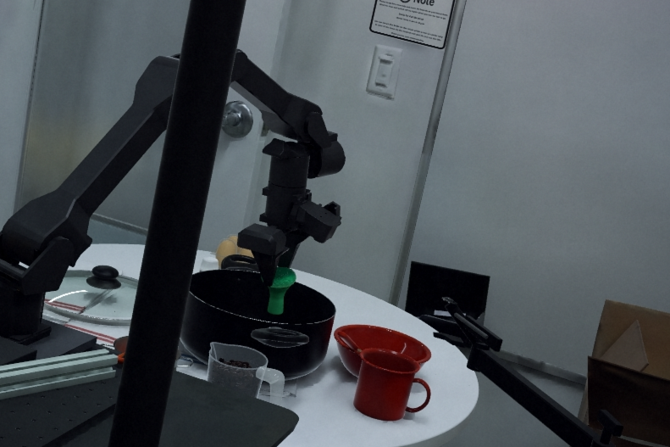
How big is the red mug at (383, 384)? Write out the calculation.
Actual size ≈ 10.7 cm
Opposite edges: (357, 381), (430, 391)
Size in the image = √((430 - 357)² + (391 - 381)²) = 74 px
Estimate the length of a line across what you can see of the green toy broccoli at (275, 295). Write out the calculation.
Actual size ≈ 7.7 cm
Opposite edges: (269, 312), (287, 268)
Size in the image = √((287 - 269)² + (312 - 268)²) = 48 px
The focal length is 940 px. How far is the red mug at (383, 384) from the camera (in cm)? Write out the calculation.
Distance = focal length · actual size / size in the image = 940 · 10.7 / 74 = 135.9 cm
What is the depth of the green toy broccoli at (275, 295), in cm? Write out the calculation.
Distance = focal length · actual size / size in the image = 940 · 7.7 / 48 = 150.8 cm
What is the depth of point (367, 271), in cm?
242.1
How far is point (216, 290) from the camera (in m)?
1.578
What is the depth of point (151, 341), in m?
0.683
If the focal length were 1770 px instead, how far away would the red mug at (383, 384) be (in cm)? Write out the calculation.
Distance = focal length · actual size / size in the image = 1770 · 10.7 / 74 = 255.9 cm
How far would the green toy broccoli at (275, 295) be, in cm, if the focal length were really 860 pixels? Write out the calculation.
Distance = focal length · actual size / size in the image = 860 · 7.7 / 48 = 138.0 cm
